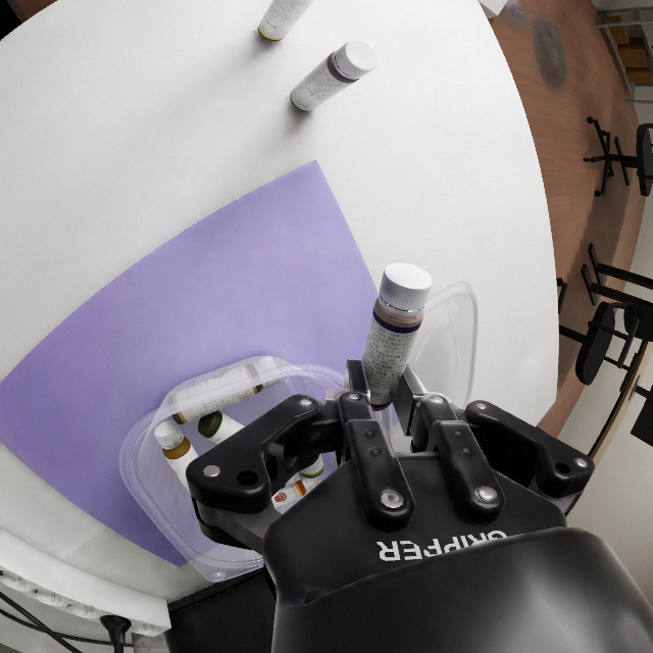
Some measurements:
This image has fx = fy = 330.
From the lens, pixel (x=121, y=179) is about 16 centimetres away.
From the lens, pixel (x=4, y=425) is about 15 centimetres away.
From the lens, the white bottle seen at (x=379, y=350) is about 14 centimetres away.
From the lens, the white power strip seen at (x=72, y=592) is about 18 centimetres away.
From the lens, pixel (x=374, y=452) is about 9 centimetres away.
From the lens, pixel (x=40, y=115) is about 12 centimetres away.
